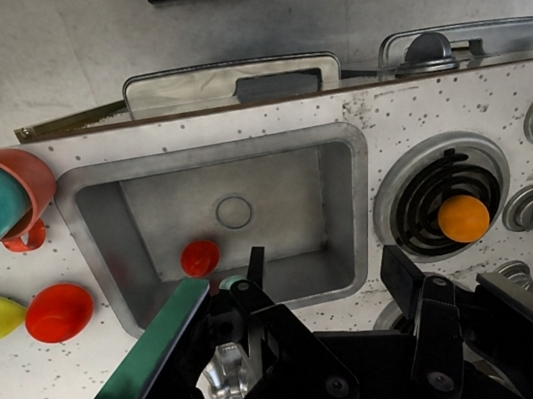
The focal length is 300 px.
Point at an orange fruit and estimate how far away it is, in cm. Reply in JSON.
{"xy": [466, 215], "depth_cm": 24.7}
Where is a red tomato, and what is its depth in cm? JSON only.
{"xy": [62, 302], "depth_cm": 24.3}
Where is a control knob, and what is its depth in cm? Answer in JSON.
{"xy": [433, 50], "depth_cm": 27.1}
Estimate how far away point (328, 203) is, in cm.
33.6
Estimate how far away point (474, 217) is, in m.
0.246
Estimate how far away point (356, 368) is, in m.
0.083
